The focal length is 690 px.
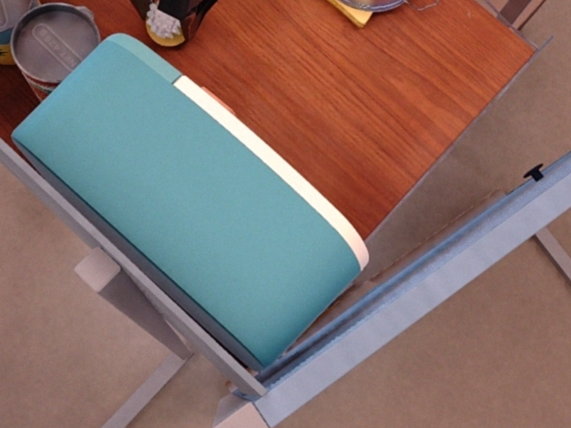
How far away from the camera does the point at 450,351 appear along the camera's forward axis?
1.28 metres

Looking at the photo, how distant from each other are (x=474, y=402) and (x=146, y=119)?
1.03 m

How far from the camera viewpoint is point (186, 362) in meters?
1.23

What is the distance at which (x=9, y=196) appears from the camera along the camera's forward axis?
4.210 feet

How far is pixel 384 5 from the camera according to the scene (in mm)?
620

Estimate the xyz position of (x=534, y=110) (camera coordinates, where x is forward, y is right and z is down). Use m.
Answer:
(1.425, 0.516, -0.214)

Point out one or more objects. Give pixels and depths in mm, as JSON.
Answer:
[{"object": "yellow cloth", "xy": [351, 13], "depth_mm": 621}]

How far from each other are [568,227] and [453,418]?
0.45 m

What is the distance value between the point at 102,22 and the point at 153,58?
0.20 m

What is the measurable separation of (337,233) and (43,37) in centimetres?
27.8

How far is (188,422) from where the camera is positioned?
1.21m

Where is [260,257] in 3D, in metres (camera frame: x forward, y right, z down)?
(0.413, -0.015, 0.026)

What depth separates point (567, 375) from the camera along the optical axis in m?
1.29

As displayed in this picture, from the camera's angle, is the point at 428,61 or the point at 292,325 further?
the point at 428,61

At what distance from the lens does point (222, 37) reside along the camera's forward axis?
0.61m

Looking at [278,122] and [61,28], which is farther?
[278,122]

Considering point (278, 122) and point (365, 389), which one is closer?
point (278, 122)

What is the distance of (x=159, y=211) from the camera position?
41.4 cm
